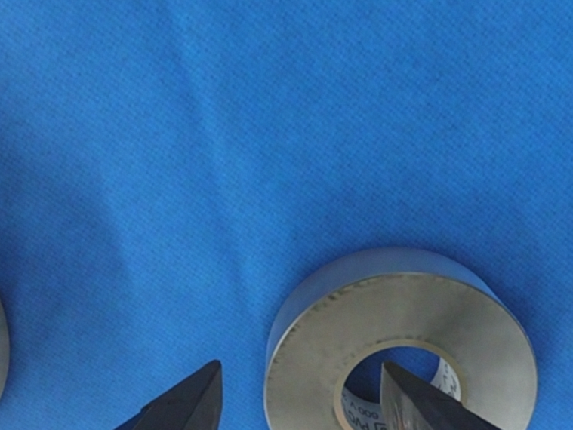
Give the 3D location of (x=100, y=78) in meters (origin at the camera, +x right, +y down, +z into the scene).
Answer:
(-0.049, -0.036, 0.132)

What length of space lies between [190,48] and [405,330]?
0.093 metres

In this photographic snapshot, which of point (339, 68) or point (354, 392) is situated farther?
point (354, 392)

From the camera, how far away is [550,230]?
0.471 ft

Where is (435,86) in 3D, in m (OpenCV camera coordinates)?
(0.040, -0.034, 0.132)

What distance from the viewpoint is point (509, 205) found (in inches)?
5.57

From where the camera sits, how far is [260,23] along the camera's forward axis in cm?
12.8

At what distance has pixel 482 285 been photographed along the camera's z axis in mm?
134

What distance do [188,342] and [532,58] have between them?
127mm

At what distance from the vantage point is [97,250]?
14.6 centimetres

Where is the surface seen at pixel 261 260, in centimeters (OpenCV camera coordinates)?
(-0.7, 1.3, 14.7)

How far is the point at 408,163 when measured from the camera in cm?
13.8

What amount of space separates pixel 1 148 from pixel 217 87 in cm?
6.3

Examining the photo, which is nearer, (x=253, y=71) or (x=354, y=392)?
(x=253, y=71)

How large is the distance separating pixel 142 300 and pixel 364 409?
76 millimetres

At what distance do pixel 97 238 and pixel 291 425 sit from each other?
0.077 m

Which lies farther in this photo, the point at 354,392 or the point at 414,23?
the point at 354,392

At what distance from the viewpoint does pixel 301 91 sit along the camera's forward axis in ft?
0.436

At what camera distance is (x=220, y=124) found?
136 mm

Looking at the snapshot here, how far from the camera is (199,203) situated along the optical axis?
0.466ft

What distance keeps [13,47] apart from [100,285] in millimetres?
69
